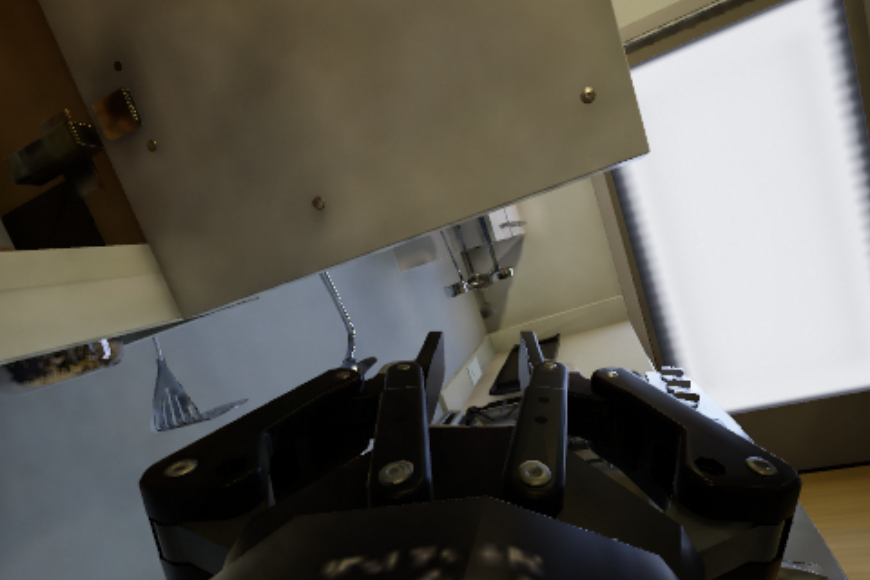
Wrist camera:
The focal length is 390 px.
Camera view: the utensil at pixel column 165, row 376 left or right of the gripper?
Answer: Looks like left.
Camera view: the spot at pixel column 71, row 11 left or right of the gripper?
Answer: Looks like left.
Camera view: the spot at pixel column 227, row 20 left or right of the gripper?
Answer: Looks like left.
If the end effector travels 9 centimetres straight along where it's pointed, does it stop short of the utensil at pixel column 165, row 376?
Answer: yes
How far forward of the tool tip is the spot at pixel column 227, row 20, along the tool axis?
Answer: 8.3 centimetres or so.
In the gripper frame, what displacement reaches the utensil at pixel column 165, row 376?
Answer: The gripper should go 33.9 centimetres left, 11.4 centimetres down and 20.9 centimetres forward.
